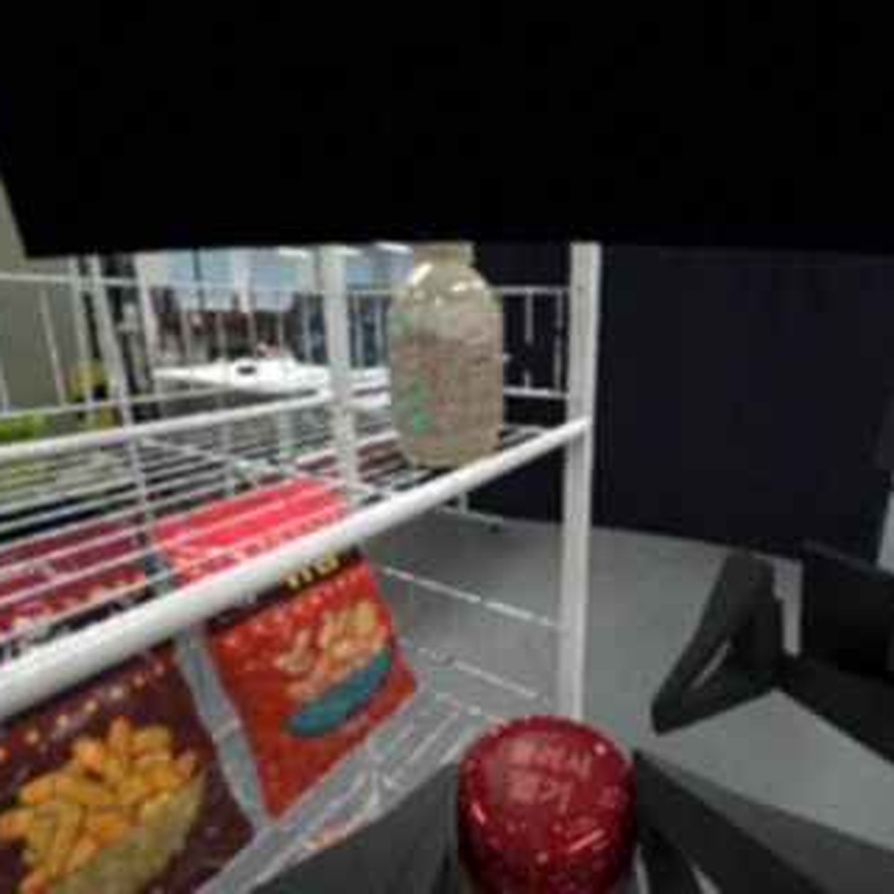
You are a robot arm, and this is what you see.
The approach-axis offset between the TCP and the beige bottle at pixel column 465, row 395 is 162 millimetres.
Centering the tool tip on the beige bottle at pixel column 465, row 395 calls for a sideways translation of 28 millimetres left.
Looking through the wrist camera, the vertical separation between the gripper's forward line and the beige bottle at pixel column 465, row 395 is 91 millimetres up.
